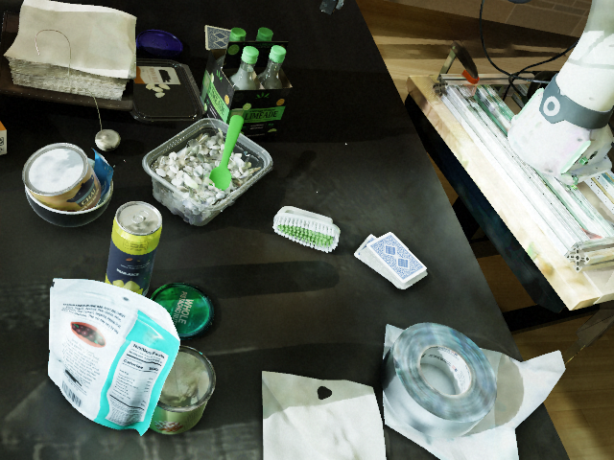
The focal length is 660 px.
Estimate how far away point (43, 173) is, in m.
0.88
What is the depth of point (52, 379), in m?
0.79
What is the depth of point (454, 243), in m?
1.17
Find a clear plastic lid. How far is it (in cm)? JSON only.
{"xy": [169, 71], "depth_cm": 124.1}
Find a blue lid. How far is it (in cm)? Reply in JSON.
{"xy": [161, 39], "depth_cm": 129.5}
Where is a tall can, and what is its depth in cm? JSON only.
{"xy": [137, 254], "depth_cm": 80.7}
